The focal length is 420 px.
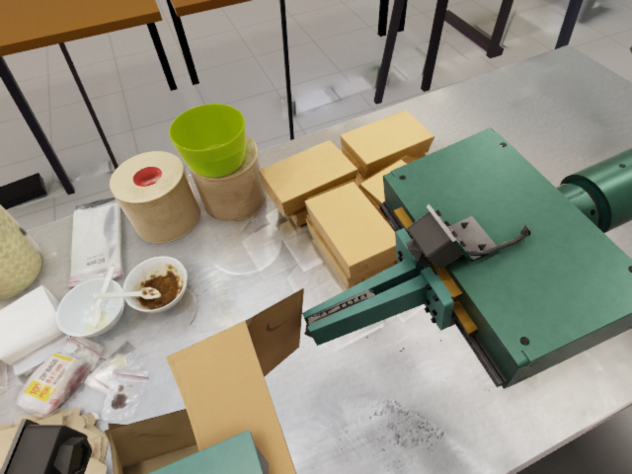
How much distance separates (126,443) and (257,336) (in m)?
0.108

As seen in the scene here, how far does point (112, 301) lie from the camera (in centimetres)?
68.5

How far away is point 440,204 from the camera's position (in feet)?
0.889

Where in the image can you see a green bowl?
[208, 137]

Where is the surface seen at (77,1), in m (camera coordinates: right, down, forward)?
(-0.823, -0.813, 1.444)

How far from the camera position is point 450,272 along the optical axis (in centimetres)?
24.6

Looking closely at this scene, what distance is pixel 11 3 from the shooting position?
57.47 inches

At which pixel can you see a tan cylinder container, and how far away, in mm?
[181, 215], 742 mm

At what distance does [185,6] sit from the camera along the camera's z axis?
1.385 m

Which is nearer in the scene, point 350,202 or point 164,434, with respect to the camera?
point 164,434

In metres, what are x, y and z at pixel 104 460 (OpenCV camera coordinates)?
(-0.277, 0.293, 0.548)

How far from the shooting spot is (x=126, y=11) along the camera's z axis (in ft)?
4.521

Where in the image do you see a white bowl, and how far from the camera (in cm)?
(173, 283), 69.4 cm

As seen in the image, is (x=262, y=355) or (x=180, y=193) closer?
(x=262, y=355)

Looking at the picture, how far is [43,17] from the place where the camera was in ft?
4.526

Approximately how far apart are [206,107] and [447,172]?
537 mm

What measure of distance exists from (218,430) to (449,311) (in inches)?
5.57

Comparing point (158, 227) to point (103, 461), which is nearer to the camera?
point (103, 461)

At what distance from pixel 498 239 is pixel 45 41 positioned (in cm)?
155.0

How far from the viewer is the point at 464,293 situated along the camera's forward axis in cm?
24.2

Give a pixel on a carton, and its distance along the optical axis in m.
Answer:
(336, 209), 0.653 m
